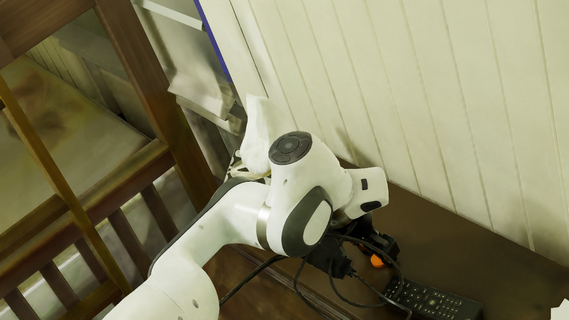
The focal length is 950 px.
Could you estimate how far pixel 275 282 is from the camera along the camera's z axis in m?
1.684

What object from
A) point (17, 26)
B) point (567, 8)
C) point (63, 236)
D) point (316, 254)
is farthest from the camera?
point (63, 236)

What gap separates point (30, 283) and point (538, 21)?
1.471 meters

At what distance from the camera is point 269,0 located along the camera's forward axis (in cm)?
170.9

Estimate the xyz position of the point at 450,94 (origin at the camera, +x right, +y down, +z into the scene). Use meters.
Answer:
(0.259, -0.103, 1.479)

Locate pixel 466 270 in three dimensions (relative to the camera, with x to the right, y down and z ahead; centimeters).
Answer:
(29.9, 18.2, 156.3)

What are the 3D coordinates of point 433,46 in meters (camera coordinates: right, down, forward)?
(0.224, -0.172, 1.431)

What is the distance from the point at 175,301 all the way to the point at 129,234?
3.821ft

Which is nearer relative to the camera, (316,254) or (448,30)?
(448,30)

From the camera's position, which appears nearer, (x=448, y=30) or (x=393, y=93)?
(x=448, y=30)

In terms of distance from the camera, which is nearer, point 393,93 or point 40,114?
point 393,93

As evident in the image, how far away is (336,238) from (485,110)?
302 mm

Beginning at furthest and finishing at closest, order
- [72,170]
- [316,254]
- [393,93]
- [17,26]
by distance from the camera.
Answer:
[72,170], [17,26], [393,93], [316,254]

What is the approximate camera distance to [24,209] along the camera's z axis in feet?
8.052

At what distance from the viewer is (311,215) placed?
1361 millimetres

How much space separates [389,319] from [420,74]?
0.399 m

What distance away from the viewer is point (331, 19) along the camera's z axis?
1596mm

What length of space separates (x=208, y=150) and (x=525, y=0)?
1323 millimetres

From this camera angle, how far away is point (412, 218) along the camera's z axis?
1683 mm

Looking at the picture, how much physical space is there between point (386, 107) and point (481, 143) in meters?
0.209

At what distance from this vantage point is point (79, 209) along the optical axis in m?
2.105

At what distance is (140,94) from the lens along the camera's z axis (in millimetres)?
2214

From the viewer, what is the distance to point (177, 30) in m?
2.084
